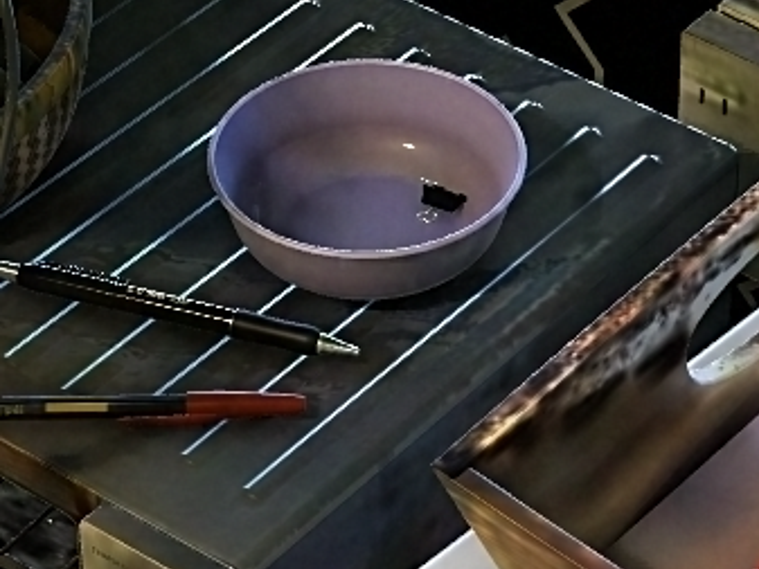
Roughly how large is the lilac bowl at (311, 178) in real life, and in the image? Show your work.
Real span: about 11.5 cm
Edges: (210, 178), (521, 178)
Span in the image = 521 - 210 = 311 px
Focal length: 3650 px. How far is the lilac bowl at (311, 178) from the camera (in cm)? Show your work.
Depth = focal length * real span / span in the image = 3650 * 11.5 / 311 = 135.0 cm
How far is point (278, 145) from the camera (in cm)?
139.1
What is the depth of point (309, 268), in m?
1.320
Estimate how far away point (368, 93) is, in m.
1.398
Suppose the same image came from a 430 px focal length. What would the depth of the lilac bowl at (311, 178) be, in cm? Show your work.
Depth = focal length * real span / span in the image = 430 * 11.5 / 311 = 15.9 cm
